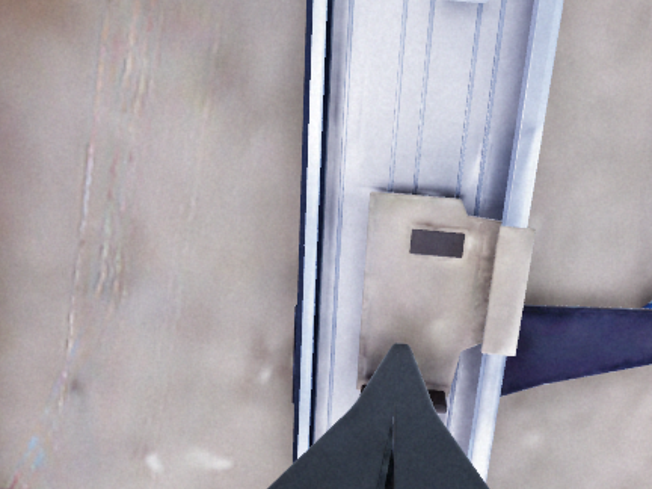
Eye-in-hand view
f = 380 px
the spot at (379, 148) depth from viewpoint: 0.100 m
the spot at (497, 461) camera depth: 0.128 m
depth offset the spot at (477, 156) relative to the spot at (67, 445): -0.054 m
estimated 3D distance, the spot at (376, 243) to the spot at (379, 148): 0.026 m
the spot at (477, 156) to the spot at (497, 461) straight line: 0.110 m
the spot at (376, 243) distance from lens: 0.101 m
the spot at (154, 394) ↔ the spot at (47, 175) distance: 0.077 m
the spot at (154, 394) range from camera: 0.141 m
